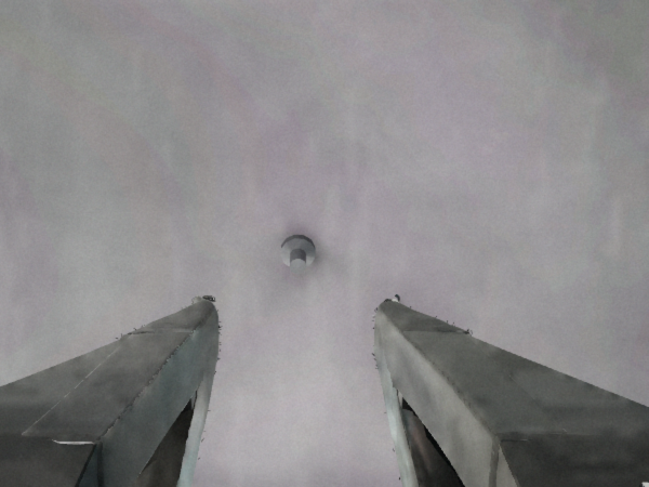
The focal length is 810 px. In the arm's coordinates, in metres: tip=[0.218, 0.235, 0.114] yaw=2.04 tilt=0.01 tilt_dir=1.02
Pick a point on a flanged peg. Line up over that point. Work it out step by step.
Flanged peg: pixel (293, 258)
Spot straight below the gripper: (297, 261)
Gap right in the image: about -0.001 m
Gap up in the image: about 0.000 m
Image right, in the arm's axes = (cos(yaw), sin(yaw)) = (cos(2.04), sin(2.04)) = (-0.452, 0.892)
Image up, in the arm's axes = (-sin(yaw), cos(yaw)) = (-0.892, -0.452)
Move = gap right * image right + gap up * image up = -0.001 * (-0.452, 0.892) + 0.000 * (-0.892, -0.452) = (0.000, -0.001) m
New position = tip + move = (0.218, 0.235) + (0.000, -0.001) = (0.218, 0.234) m
Length of the move = sqrt(0.000^2 + (-0.001)^2) = 0.001 m
Lined up before moving (within 0.02 m)? 0.001 < 0.02, so yes
